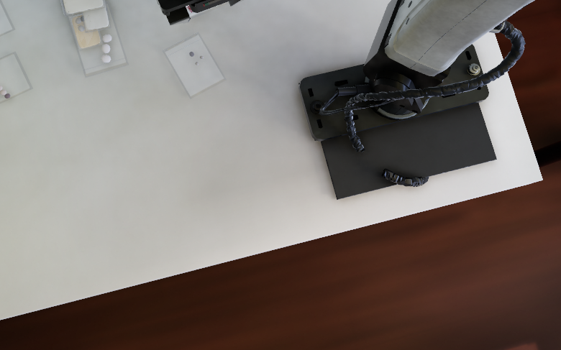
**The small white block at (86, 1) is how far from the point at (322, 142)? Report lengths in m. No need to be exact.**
~0.29m

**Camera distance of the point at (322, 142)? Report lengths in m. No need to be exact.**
~0.68m

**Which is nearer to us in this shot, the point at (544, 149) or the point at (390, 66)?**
The point at (390, 66)

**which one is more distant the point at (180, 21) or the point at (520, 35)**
The point at (180, 21)

